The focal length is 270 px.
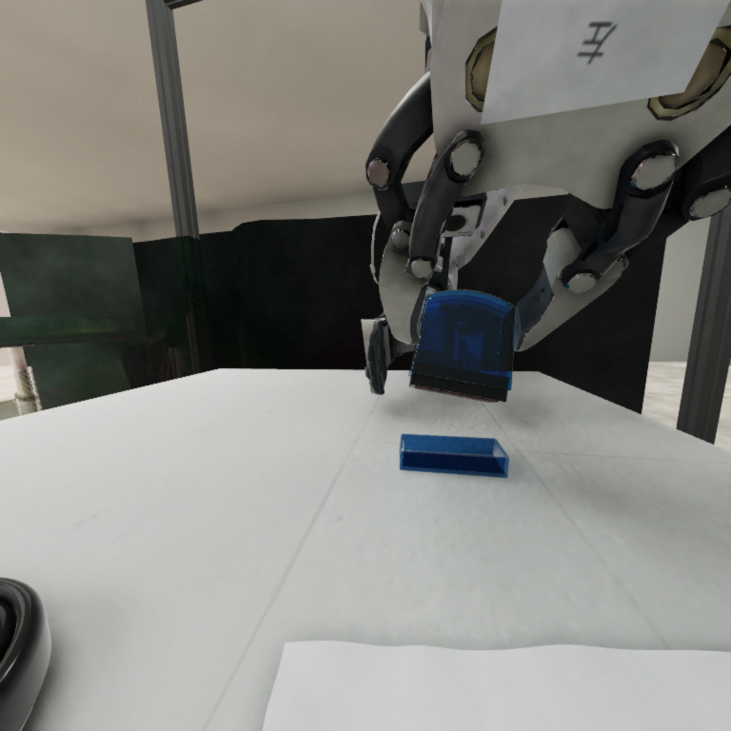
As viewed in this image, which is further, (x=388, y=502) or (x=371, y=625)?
(x=388, y=502)

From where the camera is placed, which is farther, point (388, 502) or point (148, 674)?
point (388, 502)

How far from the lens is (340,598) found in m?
0.07

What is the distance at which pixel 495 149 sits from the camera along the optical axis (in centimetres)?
7.0

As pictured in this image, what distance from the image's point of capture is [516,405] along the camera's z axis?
22.3cm

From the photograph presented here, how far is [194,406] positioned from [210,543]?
0.614 feet

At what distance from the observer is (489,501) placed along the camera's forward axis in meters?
0.11

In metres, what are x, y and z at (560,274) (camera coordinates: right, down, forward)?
(0.070, -0.033, 0.095)

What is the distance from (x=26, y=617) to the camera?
0.06 metres

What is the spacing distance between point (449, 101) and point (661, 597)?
0.14 metres

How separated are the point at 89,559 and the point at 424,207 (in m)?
0.15

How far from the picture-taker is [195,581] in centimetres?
7.6

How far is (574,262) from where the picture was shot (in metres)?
0.09

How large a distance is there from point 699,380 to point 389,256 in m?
1.31

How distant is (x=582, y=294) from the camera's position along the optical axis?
0.334ft

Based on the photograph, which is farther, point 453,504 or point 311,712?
point 453,504

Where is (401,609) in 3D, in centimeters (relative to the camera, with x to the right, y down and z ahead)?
(0.9, 6.1, 6.7)
